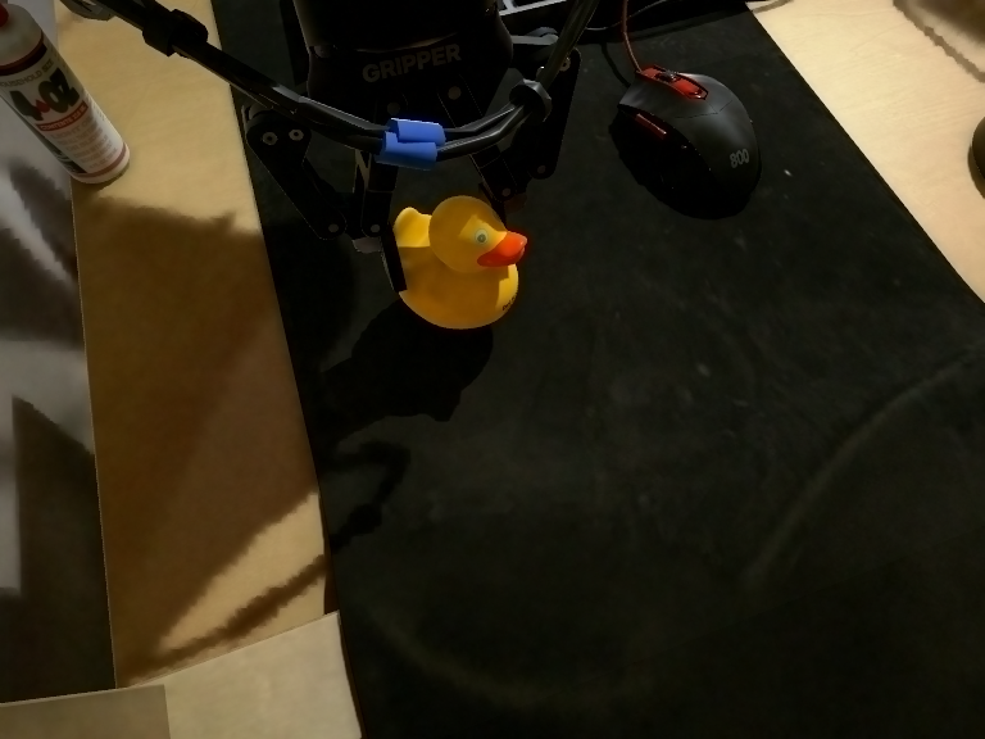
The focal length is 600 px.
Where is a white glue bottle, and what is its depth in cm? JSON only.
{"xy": [53, 112], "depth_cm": 35.6}
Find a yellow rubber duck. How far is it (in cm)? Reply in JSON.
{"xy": [449, 243], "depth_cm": 28.6}
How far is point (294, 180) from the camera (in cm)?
24.7
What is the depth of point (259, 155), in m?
0.236
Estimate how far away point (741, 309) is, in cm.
36.3
